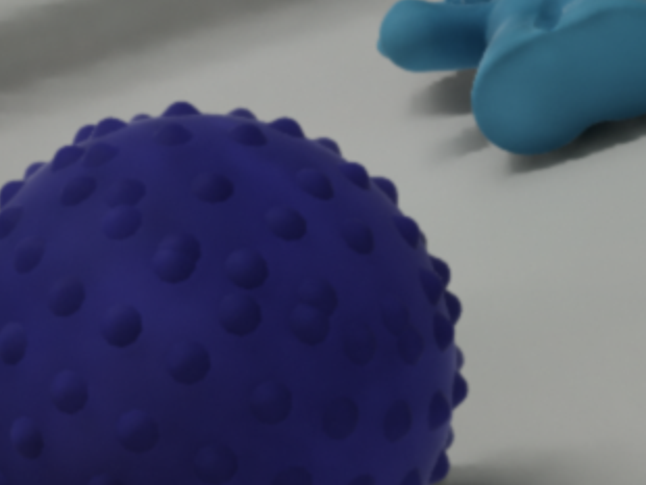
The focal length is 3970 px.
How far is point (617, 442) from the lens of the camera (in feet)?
2.17

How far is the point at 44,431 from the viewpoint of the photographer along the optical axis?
60.3 cm

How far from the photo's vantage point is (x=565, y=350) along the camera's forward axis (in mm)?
705

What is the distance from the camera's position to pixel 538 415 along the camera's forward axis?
0.68 meters

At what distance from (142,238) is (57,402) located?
0.092 ft

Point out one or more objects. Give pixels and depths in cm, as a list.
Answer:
- purple ball [84,352]: 59.9 cm

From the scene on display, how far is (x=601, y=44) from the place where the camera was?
2.583 ft

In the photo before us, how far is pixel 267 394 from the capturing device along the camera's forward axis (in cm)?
59.6

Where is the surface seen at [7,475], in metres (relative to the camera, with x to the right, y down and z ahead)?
(-0.049, 0.036, 0.612)

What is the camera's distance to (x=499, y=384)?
27.64 inches

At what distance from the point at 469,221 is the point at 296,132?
0.16 m

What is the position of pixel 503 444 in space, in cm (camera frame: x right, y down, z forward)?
(3.1, 3.4, 67.8)

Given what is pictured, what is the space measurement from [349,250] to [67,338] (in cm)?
4.6

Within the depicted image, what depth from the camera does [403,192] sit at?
810 millimetres

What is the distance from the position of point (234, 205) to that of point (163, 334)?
0.02 metres
